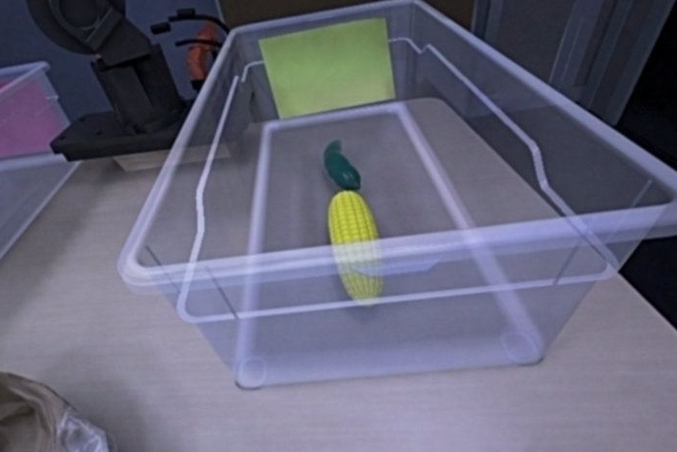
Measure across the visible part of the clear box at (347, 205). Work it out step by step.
Real size ≈ 22.0 cm
Edges: (194, 102), (552, 343)
Size in pixels = √((552 − 194)² + (343 − 102)²) = 432 px
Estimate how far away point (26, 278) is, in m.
0.276
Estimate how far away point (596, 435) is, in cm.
14.8
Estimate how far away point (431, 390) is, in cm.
17.1
